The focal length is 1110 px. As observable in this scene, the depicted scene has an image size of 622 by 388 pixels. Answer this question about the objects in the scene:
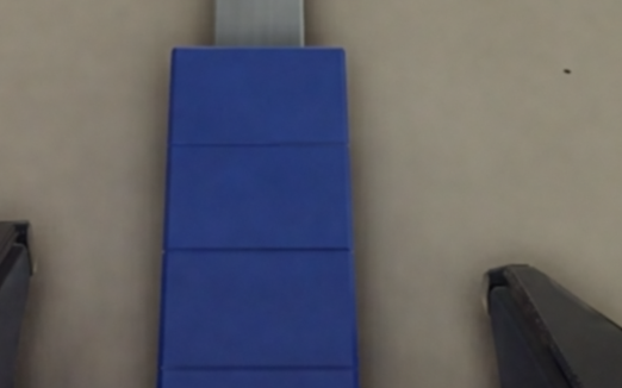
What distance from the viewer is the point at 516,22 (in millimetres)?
123

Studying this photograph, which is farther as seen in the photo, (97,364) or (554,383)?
(97,364)

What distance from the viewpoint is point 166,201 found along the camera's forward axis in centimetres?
9.5

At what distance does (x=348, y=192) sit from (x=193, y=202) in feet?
0.044

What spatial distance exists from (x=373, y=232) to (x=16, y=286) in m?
0.036

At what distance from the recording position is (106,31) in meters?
0.121

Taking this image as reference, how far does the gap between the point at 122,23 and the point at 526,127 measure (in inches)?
1.77

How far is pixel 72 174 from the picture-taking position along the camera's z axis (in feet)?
0.372

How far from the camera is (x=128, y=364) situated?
10.5cm

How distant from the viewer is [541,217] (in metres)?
0.114

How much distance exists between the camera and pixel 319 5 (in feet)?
0.405

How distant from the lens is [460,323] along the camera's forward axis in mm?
109

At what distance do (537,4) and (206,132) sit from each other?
0.153ft

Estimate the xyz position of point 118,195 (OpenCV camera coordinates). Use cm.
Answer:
(-2.0, 0.0, 11.3)

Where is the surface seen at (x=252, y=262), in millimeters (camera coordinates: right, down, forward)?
(-5, 6, 92)

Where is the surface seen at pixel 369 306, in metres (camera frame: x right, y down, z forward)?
(0.006, 0.011, 0.109)

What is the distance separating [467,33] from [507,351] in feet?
0.136

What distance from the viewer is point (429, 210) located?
0.372 feet
